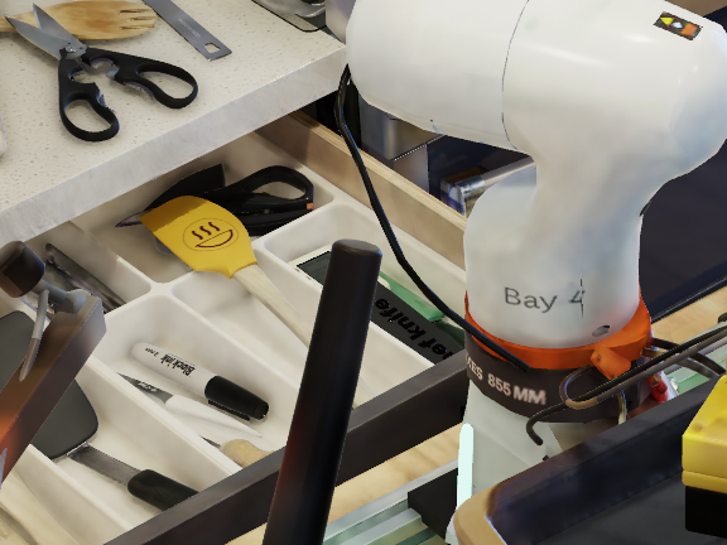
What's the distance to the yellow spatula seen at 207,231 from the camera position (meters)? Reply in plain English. Approximately 3.06 m.
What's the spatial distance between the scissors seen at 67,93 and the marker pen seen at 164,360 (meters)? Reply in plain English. Around 0.23 m, point to point.
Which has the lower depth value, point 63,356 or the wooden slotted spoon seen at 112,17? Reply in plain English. Point 63,356.
